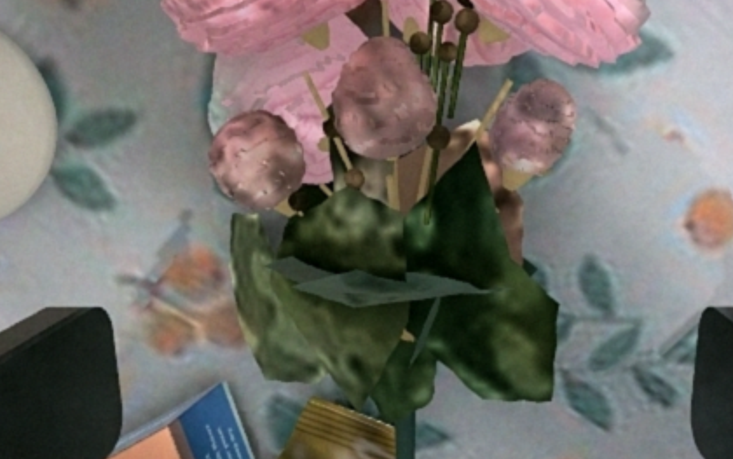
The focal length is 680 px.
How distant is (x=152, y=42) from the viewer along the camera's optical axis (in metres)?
0.271

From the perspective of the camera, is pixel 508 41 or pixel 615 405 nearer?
pixel 508 41

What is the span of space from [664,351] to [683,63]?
4.64 inches

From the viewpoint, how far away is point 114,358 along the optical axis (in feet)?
0.340

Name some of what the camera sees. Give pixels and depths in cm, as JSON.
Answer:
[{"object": "pink flower bouquet", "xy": [365, 264], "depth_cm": 20.0}]

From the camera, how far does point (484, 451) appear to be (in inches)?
11.55

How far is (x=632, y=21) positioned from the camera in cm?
15.1

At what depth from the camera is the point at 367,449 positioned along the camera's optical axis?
0.288 meters

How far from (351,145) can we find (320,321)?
0.210 ft

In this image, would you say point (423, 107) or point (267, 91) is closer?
point (423, 107)

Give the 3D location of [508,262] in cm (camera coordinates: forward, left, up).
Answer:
(19.0, -4.0, -0.9)

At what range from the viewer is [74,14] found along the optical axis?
272mm

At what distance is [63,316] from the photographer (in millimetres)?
94

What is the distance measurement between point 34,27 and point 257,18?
0.139 meters

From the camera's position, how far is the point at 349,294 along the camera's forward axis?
0.621 ft

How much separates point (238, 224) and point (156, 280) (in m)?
0.053

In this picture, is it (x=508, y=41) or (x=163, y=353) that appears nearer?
(x=508, y=41)

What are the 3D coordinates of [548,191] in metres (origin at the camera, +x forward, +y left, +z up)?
(0.268, -0.073, 0.015)
